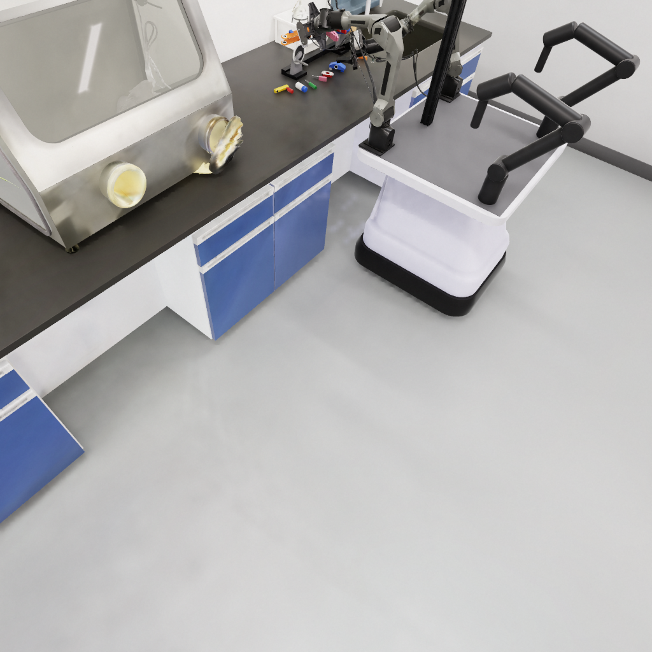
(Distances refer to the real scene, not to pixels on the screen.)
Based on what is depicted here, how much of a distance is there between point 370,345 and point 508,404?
2.173ft

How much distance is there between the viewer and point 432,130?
199.5 cm

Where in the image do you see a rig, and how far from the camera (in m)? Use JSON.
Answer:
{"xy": [291, 70], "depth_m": 2.124}

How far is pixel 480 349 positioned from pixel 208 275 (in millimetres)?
1312

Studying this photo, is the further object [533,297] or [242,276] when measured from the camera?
[533,297]

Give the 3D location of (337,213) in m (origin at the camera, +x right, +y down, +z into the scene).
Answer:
(0.070, -0.664, 2.750)

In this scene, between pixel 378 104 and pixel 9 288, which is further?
pixel 378 104

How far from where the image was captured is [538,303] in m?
2.445

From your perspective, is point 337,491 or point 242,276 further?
point 242,276

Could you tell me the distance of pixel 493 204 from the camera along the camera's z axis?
1.718 meters

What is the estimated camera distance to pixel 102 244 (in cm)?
141.4

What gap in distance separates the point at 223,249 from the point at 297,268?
0.631 m

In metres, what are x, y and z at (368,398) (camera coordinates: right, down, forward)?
(0.187, 0.316, 2.019)

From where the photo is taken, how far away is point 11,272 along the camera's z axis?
1.319 meters

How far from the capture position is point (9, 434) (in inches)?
53.63

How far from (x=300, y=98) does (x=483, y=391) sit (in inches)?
60.31

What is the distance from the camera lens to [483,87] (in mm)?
1476

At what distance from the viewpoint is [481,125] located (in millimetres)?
2060
